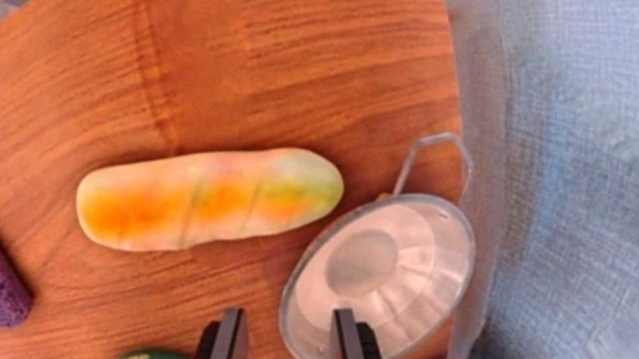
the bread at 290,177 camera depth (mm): 102
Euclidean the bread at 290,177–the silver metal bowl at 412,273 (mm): 98
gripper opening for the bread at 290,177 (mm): 30
